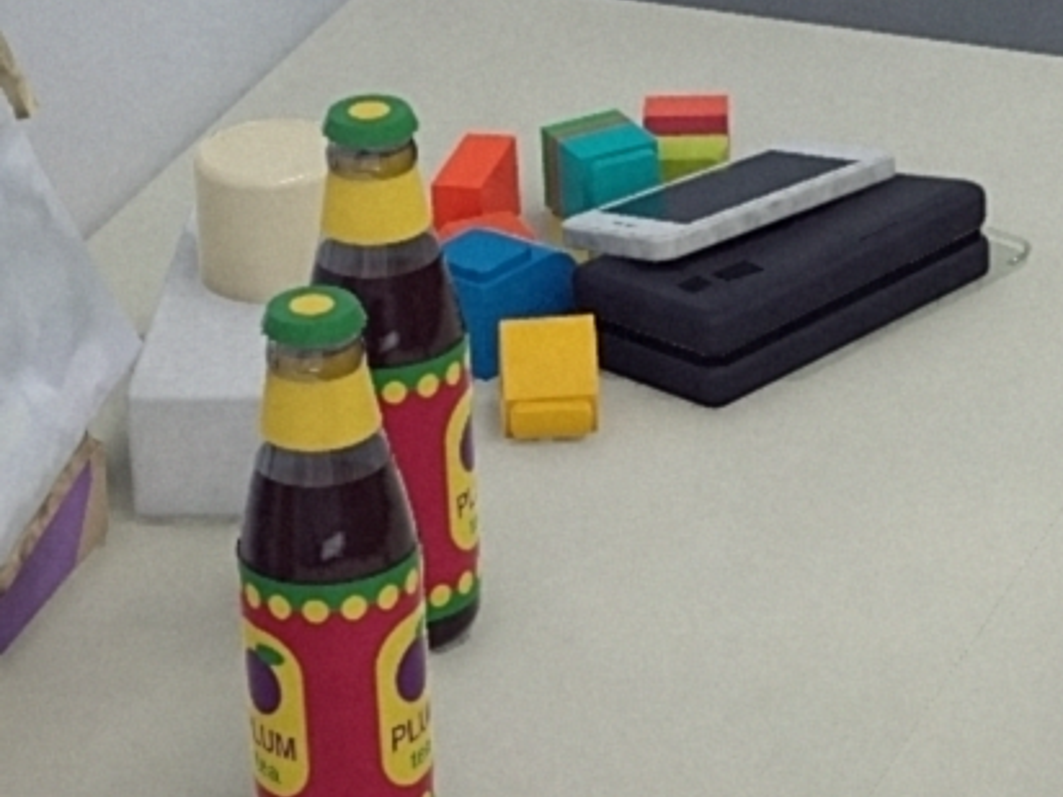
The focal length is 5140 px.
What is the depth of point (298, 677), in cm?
145.4
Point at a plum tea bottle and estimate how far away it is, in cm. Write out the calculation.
Location: (303, 607)
Endpoints: (240, 594), (422, 580)
Span in the image = √((422 − 240)² + (594 − 580)²) = 183 px
True span ≈ 5.2 cm
Depth = focal length × true span / span in the image = 5140 × 5.2 / 183 = 146.1 cm
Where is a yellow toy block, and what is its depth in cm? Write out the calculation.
Location: (563, 372)
Endpoints: (549, 317), (549, 438)
Span in the image = 438 − 317 = 121 px
True span ≈ 4.3 cm
Depth = focal length × true span / span in the image = 5140 × 4.3 / 121 = 182.7 cm
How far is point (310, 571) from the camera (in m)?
1.441
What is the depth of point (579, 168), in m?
1.858
